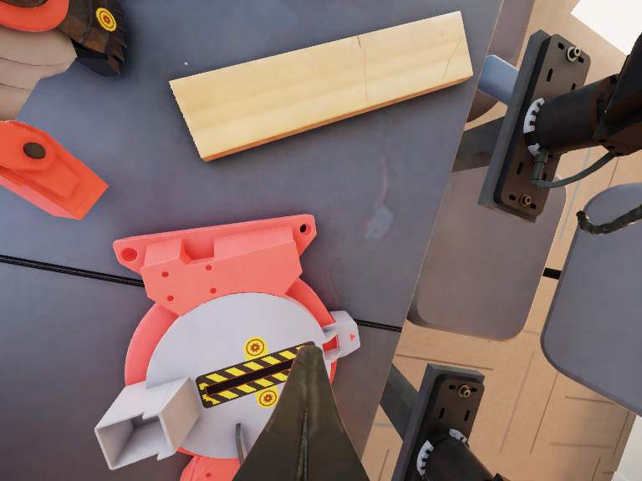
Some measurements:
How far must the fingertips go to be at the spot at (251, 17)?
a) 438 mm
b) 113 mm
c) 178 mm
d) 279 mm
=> d
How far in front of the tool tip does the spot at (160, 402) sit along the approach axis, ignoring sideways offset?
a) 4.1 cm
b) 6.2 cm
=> a
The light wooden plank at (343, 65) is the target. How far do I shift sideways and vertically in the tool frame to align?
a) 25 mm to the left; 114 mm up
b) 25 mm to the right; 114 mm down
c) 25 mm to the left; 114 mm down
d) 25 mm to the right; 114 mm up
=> d
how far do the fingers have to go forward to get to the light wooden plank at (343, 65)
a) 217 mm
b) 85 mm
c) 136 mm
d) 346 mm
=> a
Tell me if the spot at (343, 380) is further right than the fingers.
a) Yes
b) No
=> a
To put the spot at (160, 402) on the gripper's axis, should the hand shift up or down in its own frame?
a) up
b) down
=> b
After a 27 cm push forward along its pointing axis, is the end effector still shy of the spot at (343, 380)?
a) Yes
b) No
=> b
